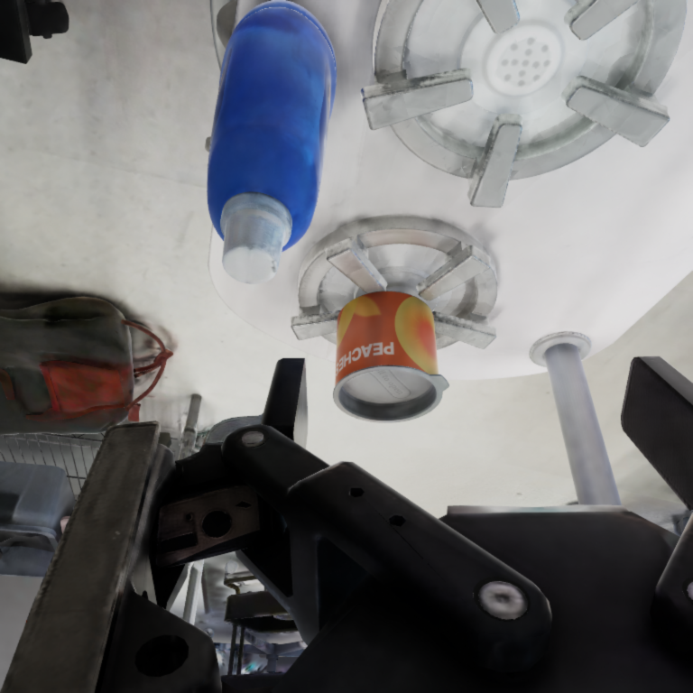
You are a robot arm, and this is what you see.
[INFO] forward fingertip travel left to the blue detergent bottle at (264, 137): 0.06 m
[INFO] forward fingertip travel left to the metal can at (380, 317): 0.18 m
[INFO] forward fingertip travel left to the surface at (684, 177): 0.18 m
[INFO] forward fingertip travel left to the surface at (292, 123): 0.07 m
[INFO] forward fingertip travel left to the surface at (383, 417): 0.18 m
[INFO] the blue detergent bottle at (264, 137) lateral offset from jaws: 0.06 m to the left
[INFO] the blue detergent bottle at (264, 137) above/below tool axis (wrist cam): 0.06 m up
[INFO] Gripper-view vertical move to the surface at (292, 123): up
